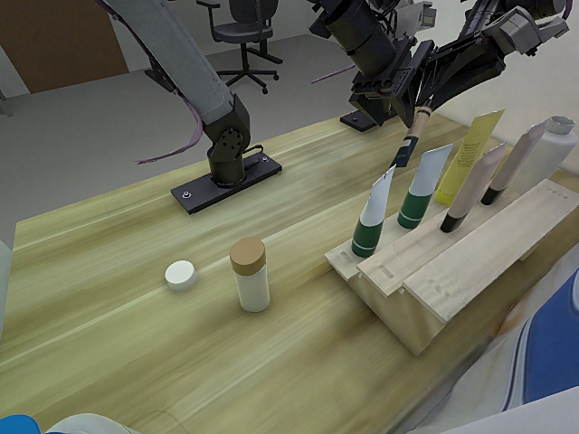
> Which is farther away in this picture, the beige cosmetic tube located at (515, 165) or the spot at (98, 432)?
The beige cosmetic tube located at (515, 165).
> For the log: distance between the spot at (556, 135) and the white container located at (254, 291)? No need to be exact.
About 21 inches.
> How far is the white container located at (254, 291) from me, looking through this camera? No need to be exact.
About 13 inches.
> What's the camera depth reading for the spot at (554, 388)? No need to be exact.
About 6 inches.
> Length of the straight line joining the beige cosmetic tube located at (515, 165) and the beige cream tube located at (486, 167)? No need to be exact.
About 4 inches.
> How far does the beige cream tube located at (486, 167) lie from the point of view of this shot? No need to be exact.
About 12 inches.
